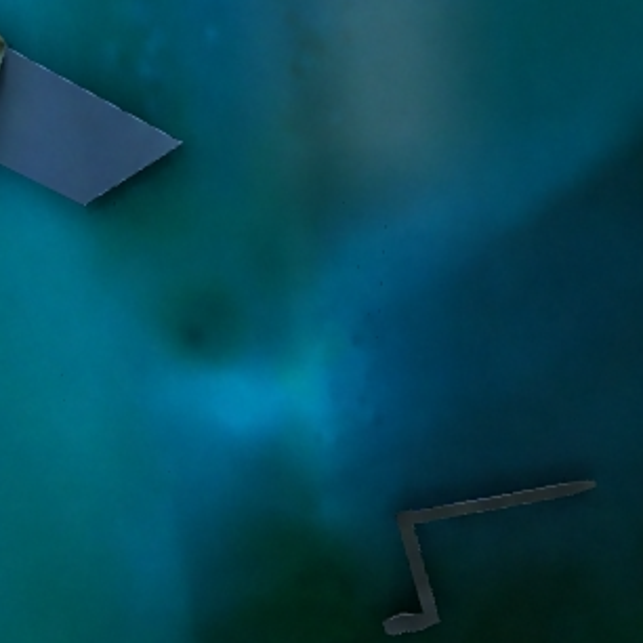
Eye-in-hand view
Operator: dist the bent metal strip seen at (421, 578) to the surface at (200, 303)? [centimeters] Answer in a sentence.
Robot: Between the bent metal strip seen at (421, 578) and the surface at (200, 303), the distance is 7.5 centimetres.
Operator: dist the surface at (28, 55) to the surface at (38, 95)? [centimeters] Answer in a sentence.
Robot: Between the surface at (28, 55) and the surface at (38, 95), the distance is 0.8 centimetres.
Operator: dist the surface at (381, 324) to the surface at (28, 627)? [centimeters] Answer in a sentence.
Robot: Between the surface at (381, 324) and the surface at (28, 627), the distance is 11.0 centimetres.
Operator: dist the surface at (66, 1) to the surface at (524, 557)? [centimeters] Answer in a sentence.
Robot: Between the surface at (66, 1) and the surface at (524, 557), the distance is 13.7 centimetres.
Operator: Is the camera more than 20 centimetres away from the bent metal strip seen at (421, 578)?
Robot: no
